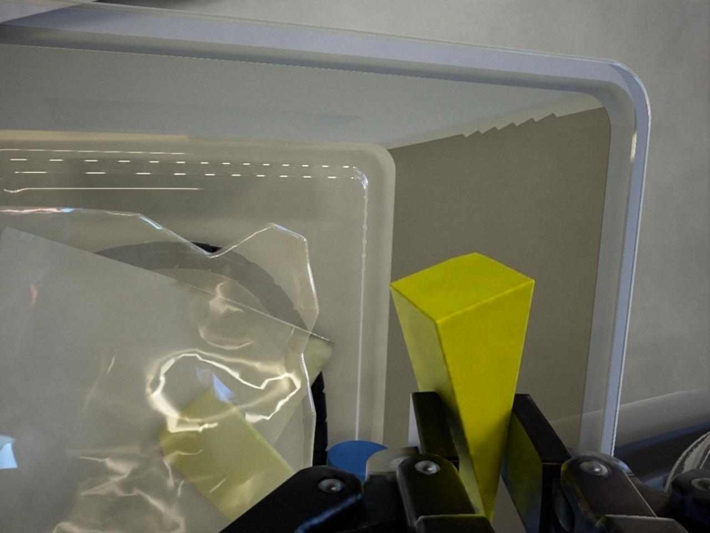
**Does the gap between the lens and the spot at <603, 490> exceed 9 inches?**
No.

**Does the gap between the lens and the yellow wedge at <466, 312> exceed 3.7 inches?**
Yes.

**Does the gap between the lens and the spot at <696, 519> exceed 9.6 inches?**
No.

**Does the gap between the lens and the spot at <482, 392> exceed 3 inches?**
Yes.

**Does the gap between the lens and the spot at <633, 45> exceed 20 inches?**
No.

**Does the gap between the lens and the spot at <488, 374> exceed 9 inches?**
No.

